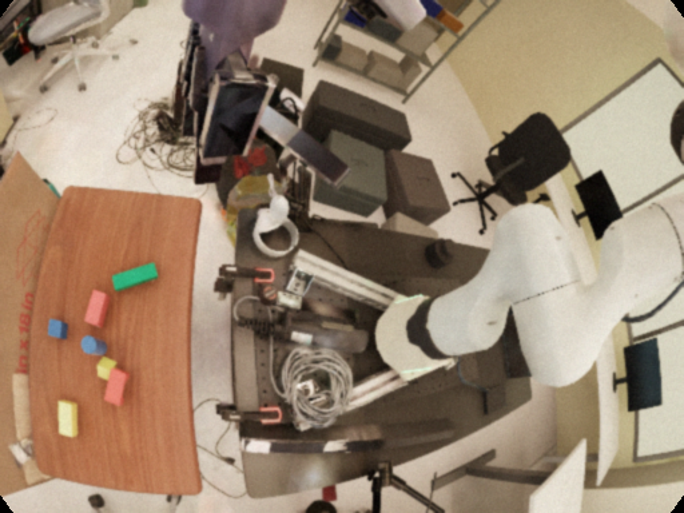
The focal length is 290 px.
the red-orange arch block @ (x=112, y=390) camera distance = 331 mm
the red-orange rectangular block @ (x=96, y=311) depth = 362 mm
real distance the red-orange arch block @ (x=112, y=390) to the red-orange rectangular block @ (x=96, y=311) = 137 mm
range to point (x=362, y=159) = 1596 mm
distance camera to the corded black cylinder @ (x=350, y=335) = 551 mm
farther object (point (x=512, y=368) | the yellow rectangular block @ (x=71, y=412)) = point (x=512, y=368)
